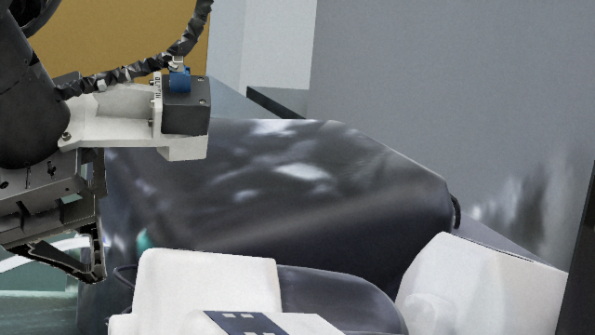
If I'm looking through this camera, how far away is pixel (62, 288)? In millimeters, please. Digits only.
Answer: 1298
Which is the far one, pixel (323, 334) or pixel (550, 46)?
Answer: pixel (550, 46)
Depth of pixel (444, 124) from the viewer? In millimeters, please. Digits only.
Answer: 1824
